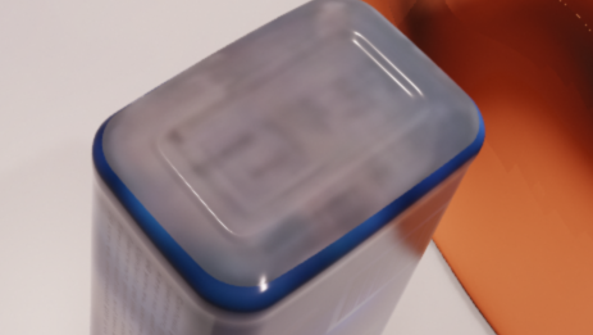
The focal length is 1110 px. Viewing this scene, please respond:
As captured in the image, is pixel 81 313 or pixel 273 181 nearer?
pixel 273 181

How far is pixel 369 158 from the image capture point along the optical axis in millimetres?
165

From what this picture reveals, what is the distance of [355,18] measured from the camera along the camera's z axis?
180 mm

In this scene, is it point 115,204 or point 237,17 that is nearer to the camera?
point 115,204

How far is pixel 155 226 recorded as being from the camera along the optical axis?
6.09 inches

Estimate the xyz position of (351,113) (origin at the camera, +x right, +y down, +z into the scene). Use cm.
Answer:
(0.8, -0.8, 17.0)

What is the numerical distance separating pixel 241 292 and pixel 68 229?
4.54 inches

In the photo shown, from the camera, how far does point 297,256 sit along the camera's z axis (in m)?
0.155

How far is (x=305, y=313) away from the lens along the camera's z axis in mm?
170

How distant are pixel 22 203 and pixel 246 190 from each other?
0.115m

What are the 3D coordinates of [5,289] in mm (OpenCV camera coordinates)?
(-65, 27, 246)

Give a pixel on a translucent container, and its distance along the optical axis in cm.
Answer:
(240, 200), 15.7 cm

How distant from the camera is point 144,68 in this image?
0.287 meters

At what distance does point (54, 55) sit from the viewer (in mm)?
284

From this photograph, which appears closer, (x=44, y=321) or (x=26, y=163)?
(x=44, y=321)

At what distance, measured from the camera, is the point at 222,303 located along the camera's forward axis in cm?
15.1

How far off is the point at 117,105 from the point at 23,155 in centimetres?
2.7
